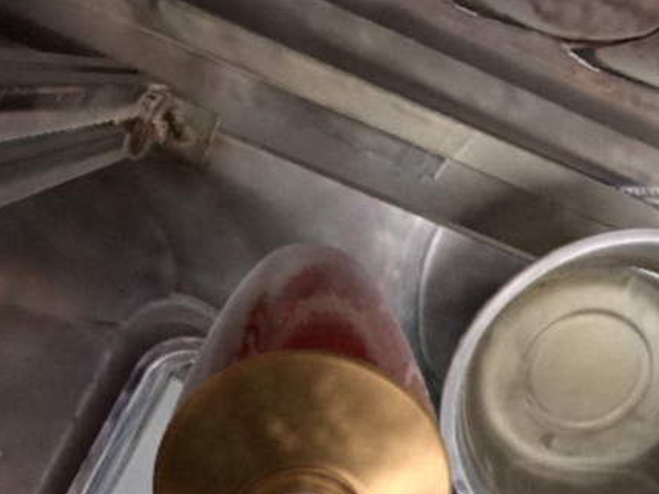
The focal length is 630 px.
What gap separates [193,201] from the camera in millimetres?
366

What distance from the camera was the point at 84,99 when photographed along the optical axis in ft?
0.764

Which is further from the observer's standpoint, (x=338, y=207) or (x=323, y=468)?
(x=338, y=207)

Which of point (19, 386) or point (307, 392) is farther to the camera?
point (19, 386)

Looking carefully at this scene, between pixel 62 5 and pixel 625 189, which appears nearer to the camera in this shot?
pixel 625 189

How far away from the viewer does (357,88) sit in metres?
0.375

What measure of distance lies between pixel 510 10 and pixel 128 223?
0.239 metres

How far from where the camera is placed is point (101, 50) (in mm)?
372

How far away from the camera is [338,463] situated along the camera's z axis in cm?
14.7

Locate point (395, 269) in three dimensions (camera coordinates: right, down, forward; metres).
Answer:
(0.040, 0.014, 0.378)

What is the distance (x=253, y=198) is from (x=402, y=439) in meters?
0.234

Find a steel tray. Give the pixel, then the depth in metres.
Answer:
[107, 454], 0.378 metres

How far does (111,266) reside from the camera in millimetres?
372

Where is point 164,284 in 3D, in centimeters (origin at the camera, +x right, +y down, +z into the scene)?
(-9.9, 2.3, 37.6)

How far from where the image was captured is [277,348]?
0.159m

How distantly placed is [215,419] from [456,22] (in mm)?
256

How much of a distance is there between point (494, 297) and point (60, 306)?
25.3cm

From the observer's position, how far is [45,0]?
364 millimetres
